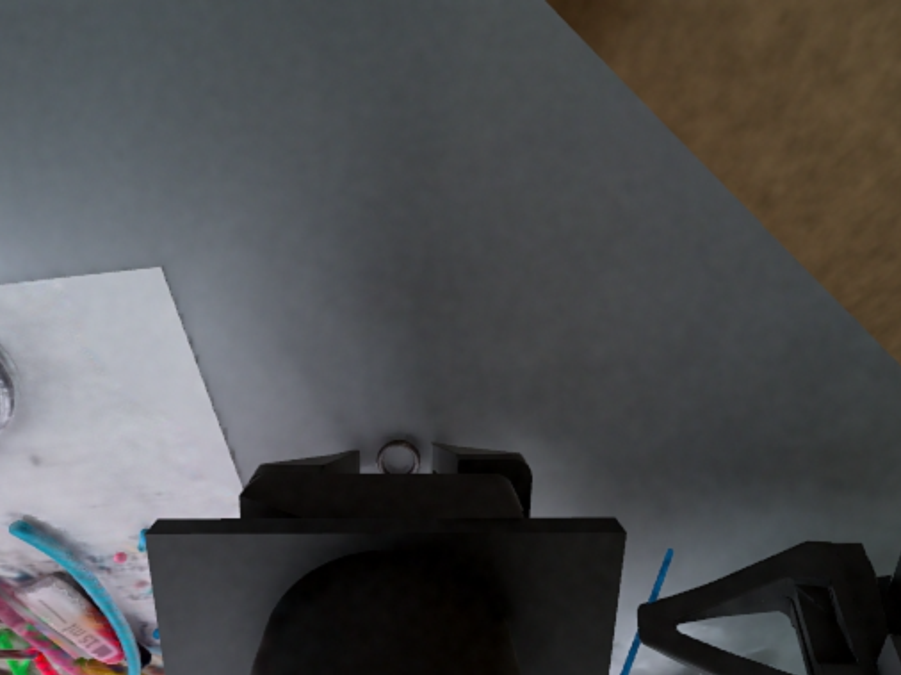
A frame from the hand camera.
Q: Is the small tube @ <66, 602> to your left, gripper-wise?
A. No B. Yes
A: B.
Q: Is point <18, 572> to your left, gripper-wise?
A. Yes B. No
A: A.
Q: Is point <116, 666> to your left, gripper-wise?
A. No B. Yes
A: B.
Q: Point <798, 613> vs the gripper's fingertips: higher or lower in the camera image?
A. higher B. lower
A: B.
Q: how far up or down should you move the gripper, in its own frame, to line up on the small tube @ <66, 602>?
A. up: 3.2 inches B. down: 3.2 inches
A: B.
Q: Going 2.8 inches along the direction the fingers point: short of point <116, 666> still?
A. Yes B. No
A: B.
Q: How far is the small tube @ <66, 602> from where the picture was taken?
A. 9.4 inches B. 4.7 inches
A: A.
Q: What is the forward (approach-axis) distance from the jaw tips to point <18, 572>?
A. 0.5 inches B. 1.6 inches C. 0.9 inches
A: A.
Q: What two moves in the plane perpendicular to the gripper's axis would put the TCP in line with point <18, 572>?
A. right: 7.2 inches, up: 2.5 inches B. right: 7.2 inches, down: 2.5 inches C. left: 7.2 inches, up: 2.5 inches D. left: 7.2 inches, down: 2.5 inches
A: D.
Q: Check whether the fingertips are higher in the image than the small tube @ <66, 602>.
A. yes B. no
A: A.
